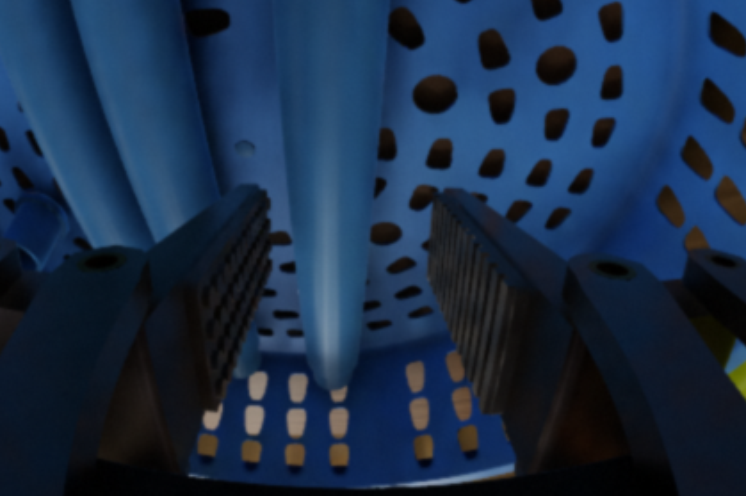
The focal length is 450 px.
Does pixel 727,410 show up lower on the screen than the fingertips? yes
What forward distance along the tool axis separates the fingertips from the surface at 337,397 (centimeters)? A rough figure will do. 11 cm
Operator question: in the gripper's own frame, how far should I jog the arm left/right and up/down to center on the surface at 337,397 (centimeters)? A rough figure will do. left 1 cm, down 14 cm
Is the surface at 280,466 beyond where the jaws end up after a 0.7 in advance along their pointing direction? yes
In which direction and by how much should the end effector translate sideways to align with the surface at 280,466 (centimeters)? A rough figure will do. left 3 cm
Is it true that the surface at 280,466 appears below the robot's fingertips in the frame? yes
